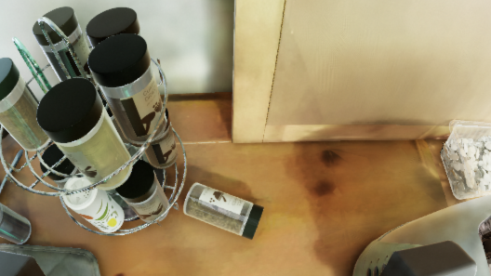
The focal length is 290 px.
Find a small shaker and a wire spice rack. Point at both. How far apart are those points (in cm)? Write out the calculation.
Small shaker: at (234, 219), depth: about 32.6 cm
Wire spice rack: at (162, 173), depth: about 39.1 cm
Gap across the image: about 10.9 cm
Depth gap = 39.1 - 32.6 = 6.5 cm
Total distance = sqrt(gap across the image^2 + depth gap^2) = sqrt(10.9^2 + 6.5^2) = 12.7 cm
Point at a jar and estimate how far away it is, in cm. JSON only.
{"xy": [16, 123], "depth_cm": 20.7}
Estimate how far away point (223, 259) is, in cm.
34.2
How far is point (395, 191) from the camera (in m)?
0.383
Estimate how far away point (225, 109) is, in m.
0.455
